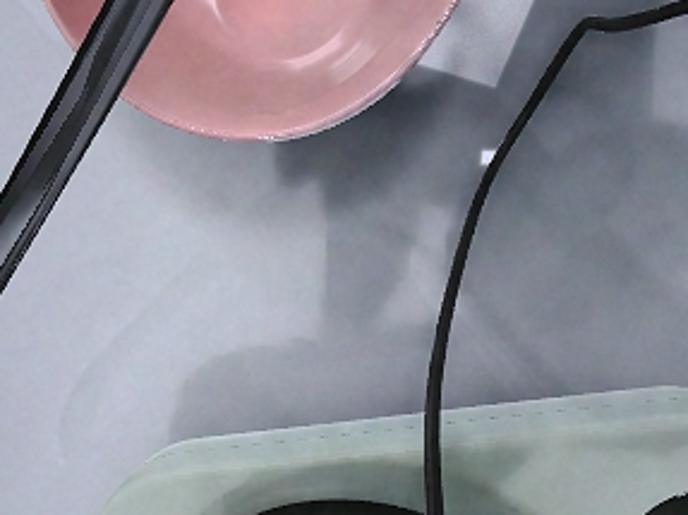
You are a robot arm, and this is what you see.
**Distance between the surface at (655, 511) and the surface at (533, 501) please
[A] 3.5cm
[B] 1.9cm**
A

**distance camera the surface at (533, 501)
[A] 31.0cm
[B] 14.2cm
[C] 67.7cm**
B

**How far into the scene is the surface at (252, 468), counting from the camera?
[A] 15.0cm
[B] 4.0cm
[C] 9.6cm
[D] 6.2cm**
A

